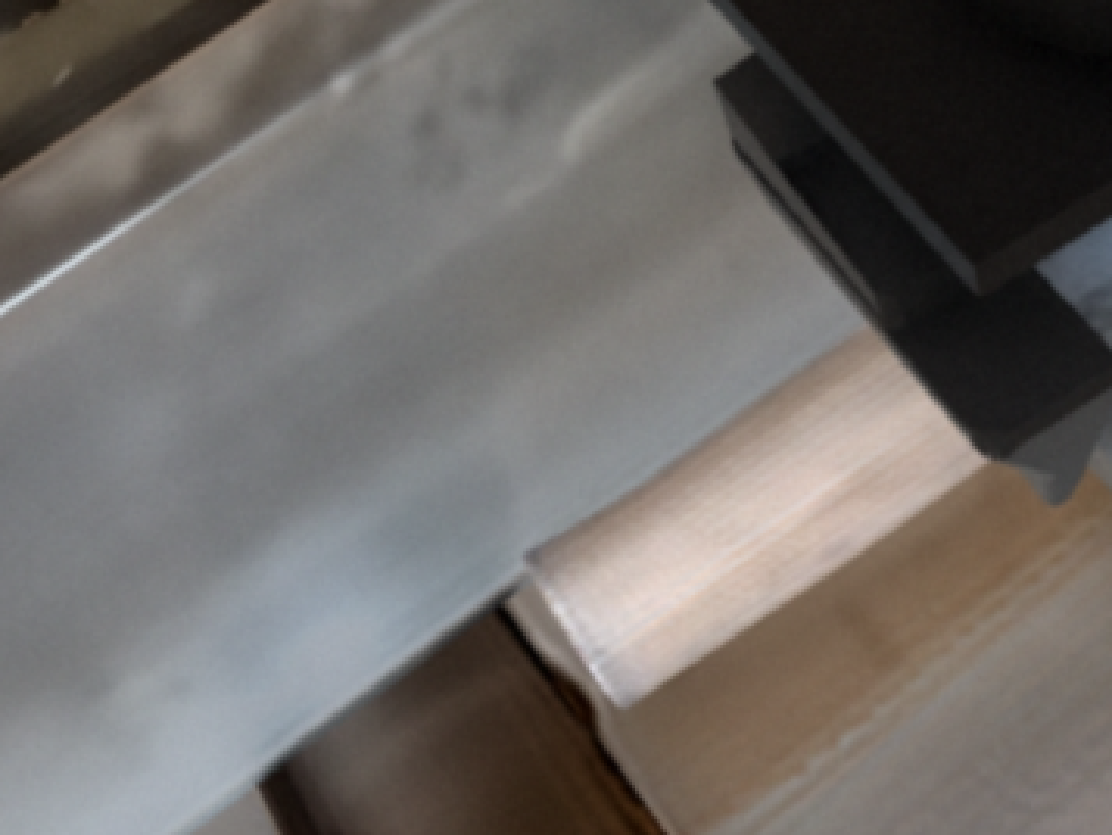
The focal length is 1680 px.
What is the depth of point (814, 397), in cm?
29.1
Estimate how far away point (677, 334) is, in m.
0.29
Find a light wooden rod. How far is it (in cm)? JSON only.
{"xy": [615, 574], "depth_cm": 28.5}
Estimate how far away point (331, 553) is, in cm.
28.0
